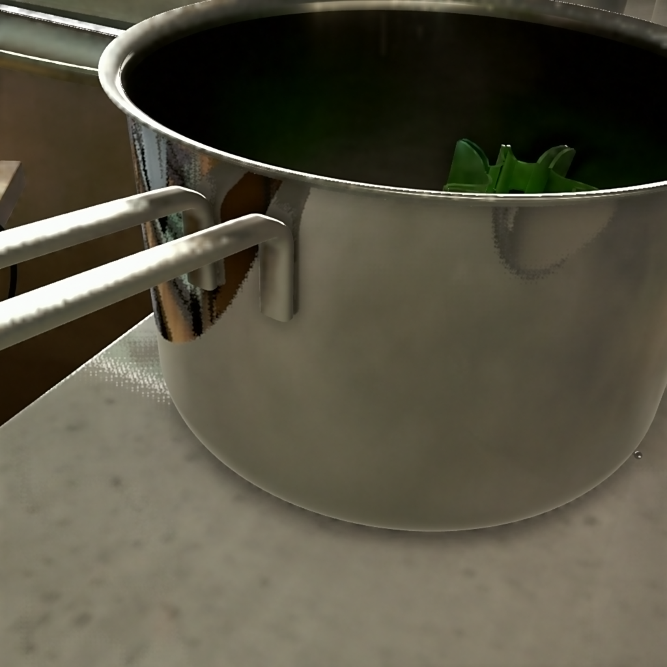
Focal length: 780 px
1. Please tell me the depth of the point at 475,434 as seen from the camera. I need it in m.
0.176 m
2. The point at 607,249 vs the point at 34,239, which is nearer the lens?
The point at 34,239
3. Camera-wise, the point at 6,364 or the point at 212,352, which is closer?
The point at 212,352
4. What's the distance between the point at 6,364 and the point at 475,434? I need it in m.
1.187 m
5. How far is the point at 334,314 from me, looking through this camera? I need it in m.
0.161 m
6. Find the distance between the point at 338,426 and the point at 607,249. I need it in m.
0.070 m
